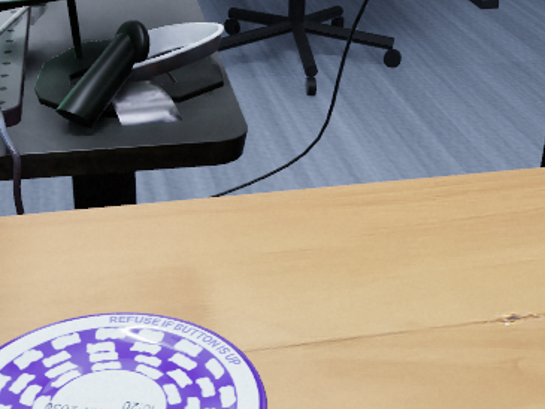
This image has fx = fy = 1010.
Prompt: How much distance separates the camera from the black handle at x=114, y=70 in cm?
Response: 68.3 centimeters

Prompt: What's the spatial distance between the spot at x=415, y=296 and the black handle at x=114, y=70 in cm?
Response: 30.0 centimeters

Prompt: So how far away from us is the spot at x=347, y=373 in this picture in cm?
Response: 42.9 centimeters

Prompt: is the spot at x=55, y=326 more distant from the lens than the spot at x=315, y=391
Response: no

Prompt: Distance, the spot at x=296, y=202 to the spot at x=347, y=373 in cm?
Response: 15.2 centimeters

Prompt: Depth order question: does the spot at x=79, y=203 come after the spot at x=296, y=202 going away from the camera?
Response: yes

Prompt: How much distance separates the camera from the spot at x=506, y=364 in cm?
Response: 43.6 centimeters

Prompt: Next, the distance between the spot at x=55, y=326 and the spot at x=79, y=203. Report lengths in cm.
Response: 92.3 centimeters

